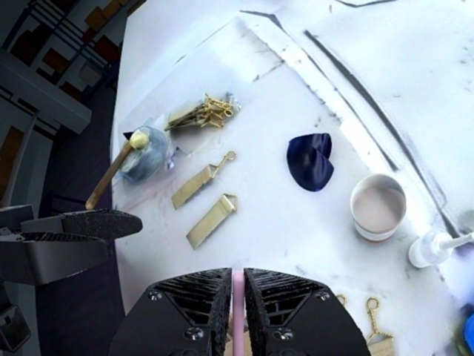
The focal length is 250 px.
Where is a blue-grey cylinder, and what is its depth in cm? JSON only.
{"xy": [150, 161], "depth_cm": 52.2}
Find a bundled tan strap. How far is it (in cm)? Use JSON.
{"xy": [192, 113], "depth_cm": 49.7}
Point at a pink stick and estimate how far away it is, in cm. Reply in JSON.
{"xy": [238, 279], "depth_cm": 10.4}
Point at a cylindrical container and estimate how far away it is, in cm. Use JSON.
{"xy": [372, 207], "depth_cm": 25.1}
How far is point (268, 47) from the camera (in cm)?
53.0
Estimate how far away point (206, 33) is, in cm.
72.1
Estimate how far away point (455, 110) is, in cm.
26.7
